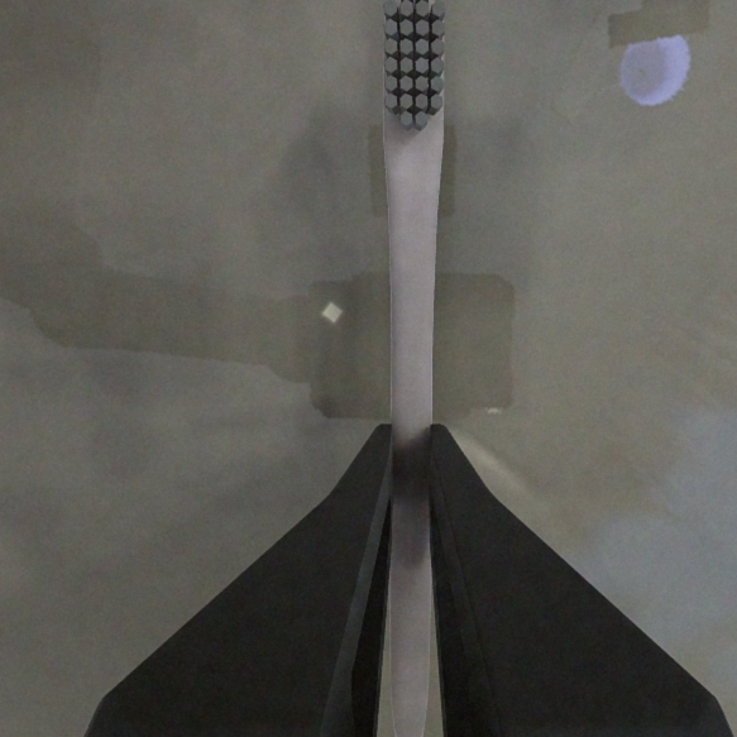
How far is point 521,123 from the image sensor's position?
0.12 metres

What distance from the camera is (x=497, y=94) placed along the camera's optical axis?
123 mm

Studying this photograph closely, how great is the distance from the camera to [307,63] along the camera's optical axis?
0.408ft

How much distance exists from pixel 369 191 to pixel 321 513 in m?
0.09

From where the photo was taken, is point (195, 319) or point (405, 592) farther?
point (195, 319)

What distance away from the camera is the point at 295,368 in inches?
5.86

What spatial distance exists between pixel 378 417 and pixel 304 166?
68 millimetres

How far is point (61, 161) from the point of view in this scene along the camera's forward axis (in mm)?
136

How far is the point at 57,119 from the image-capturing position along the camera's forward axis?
13.3 cm

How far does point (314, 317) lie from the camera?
0.14 metres

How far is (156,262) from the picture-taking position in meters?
0.14

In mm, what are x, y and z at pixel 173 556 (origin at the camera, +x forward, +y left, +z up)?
(173, 60, -59)

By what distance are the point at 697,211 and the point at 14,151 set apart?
0.539 ft

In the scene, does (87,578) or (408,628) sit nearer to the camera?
(408,628)

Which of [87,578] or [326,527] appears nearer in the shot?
[326,527]

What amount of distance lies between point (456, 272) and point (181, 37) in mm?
81

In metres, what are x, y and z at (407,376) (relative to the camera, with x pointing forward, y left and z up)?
(0.108, -0.008, -0.002)
